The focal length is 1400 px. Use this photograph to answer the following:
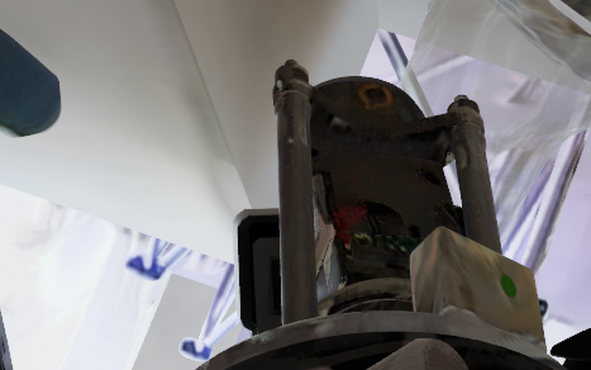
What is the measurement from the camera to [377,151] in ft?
1.112

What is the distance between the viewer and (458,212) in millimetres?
398

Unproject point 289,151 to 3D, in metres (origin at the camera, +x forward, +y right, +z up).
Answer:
(0.314, -0.001, 0.007)

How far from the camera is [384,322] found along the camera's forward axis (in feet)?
0.823

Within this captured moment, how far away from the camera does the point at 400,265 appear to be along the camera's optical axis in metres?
0.310

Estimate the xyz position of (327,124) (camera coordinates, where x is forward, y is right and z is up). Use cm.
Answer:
(33.3, 0.8, 1.4)

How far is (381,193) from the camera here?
0.326 meters

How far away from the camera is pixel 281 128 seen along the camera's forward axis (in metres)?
0.320

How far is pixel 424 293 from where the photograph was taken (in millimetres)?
262

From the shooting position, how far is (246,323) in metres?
0.394

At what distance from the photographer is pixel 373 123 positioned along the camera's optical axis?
0.335m
